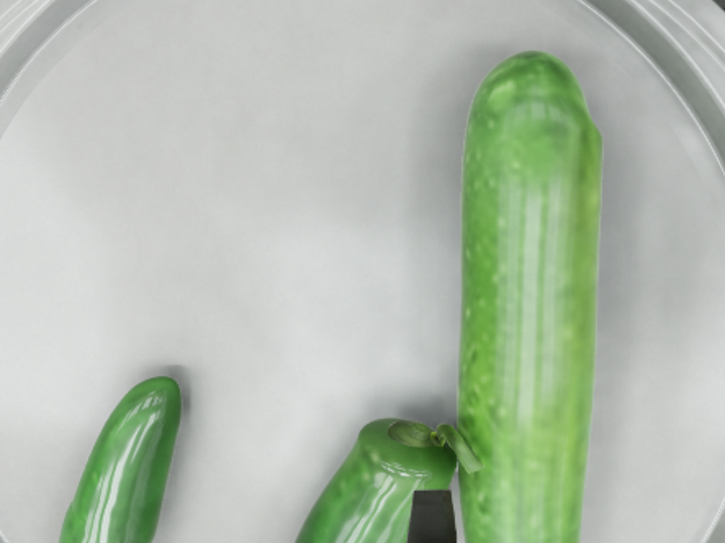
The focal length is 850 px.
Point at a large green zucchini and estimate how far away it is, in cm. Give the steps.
Pixel: (511, 283)
Edge pixels: (458, 347), (596, 352)
Size in the image = √((596 - 458)² + (352 - 347)²) = 138 px
Actual size ≈ 4.0 cm
Distance = focal length × actual size / size in the image = 850 × 4.0 / 138 = 24.6 cm
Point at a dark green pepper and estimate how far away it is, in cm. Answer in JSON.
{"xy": [138, 445], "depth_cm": 25.1}
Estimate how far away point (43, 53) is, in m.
0.242
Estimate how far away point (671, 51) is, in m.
0.245
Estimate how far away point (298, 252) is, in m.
0.262
